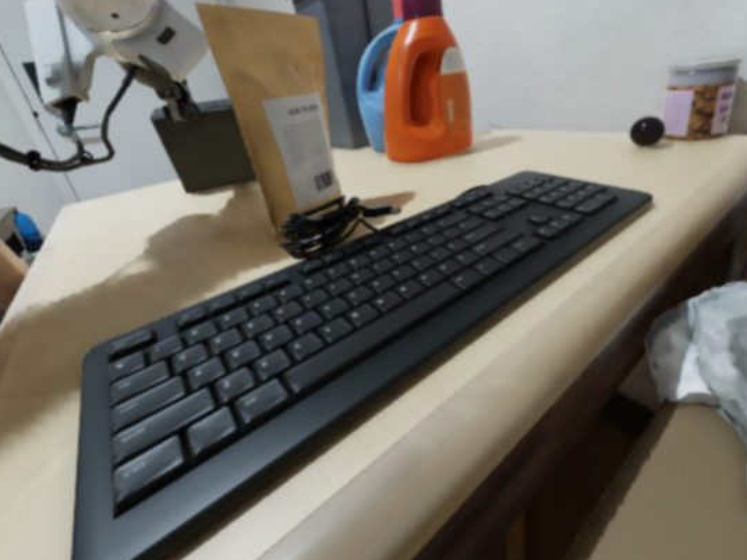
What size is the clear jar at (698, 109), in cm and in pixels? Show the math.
Actual size ≈ 11.4 cm
Endpoints: (695, 140), (705, 60)
Size in pixels = √((705 - 695)² + (140 - 60)²) = 81 px
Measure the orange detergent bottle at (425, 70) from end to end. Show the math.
Actual size ≈ 24.0 cm
Endpoints: (424, 16), (429, 161)
Size in pixels = √((429 - 424)² + (161 - 16)²) = 145 px
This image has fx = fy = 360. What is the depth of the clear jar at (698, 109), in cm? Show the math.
Depth = focal length · actual size / size in pixels = 360 · 11.4 / 81 = 50.7 cm
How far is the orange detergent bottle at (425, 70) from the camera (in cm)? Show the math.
Depth = focal length · actual size / size in pixels = 360 · 24.0 / 145 = 59.6 cm
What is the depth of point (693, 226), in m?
0.31
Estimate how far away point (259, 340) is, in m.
0.20
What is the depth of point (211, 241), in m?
0.41
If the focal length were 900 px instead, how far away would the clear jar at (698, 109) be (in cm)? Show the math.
Depth = focal length · actual size / size in pixels = 900 · 11.4 / 81 = 126.7 cm
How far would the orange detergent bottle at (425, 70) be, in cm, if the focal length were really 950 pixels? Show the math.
Depth = focal length · actual size / size in pixels = 950 · 24.0 / 145 = 157.2 cm
